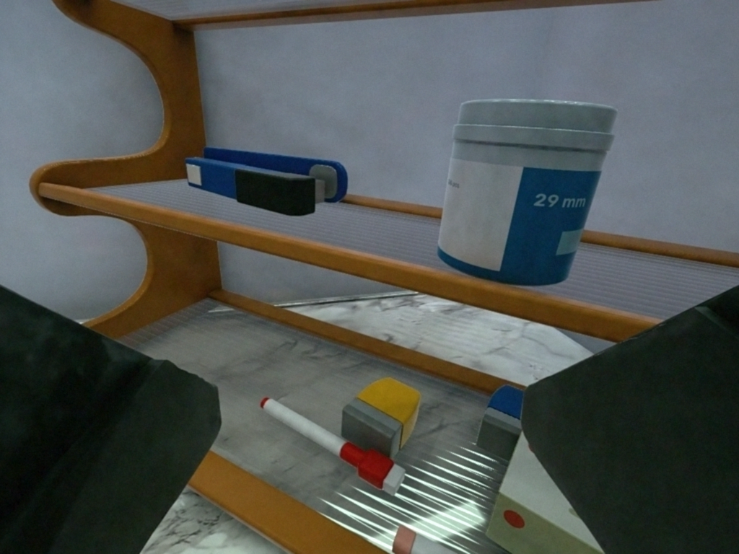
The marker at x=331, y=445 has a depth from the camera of 0.219 metres.
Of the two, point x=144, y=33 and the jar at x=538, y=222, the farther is point x=144, y=33.
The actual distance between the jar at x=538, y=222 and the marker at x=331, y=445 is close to 0.178 metres.
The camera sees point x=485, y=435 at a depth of 0.227 metres.
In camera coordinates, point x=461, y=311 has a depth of 0.457 metres.
